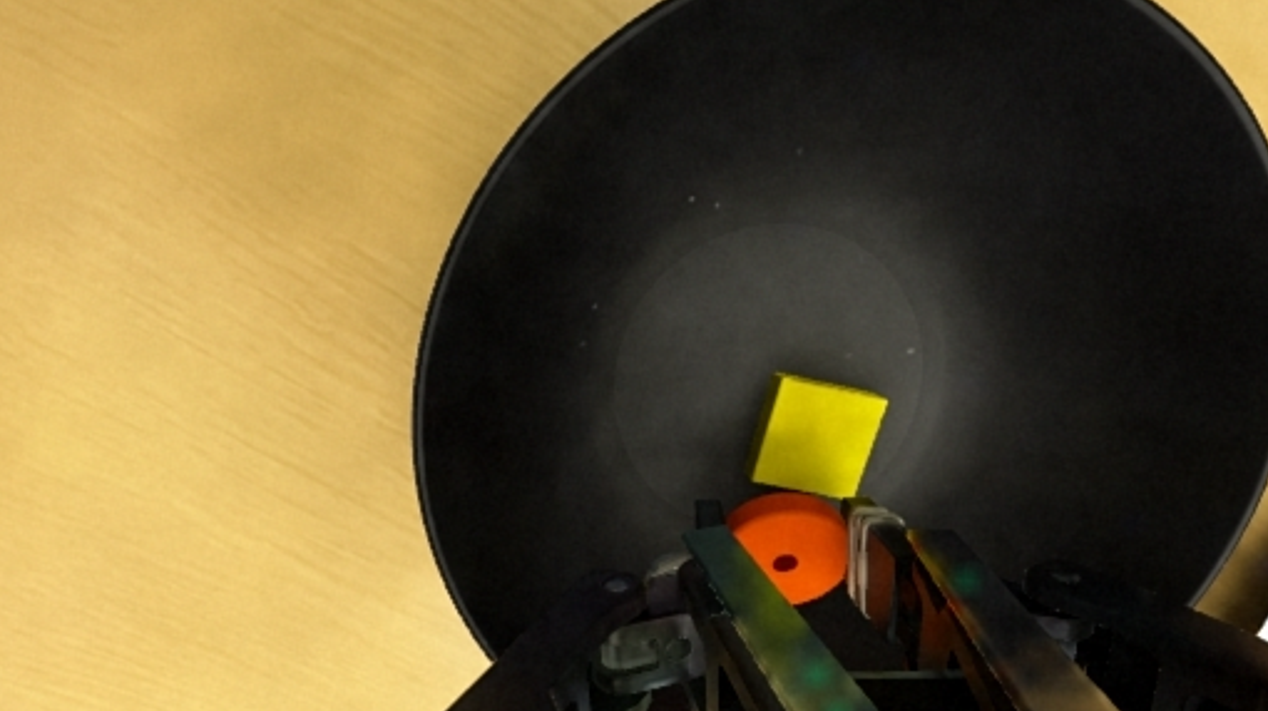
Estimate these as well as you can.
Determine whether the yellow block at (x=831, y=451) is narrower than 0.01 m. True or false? false
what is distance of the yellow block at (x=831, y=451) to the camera The estimated depth of the yellow block at (x=831, y=451) from the camera is 176 mm.
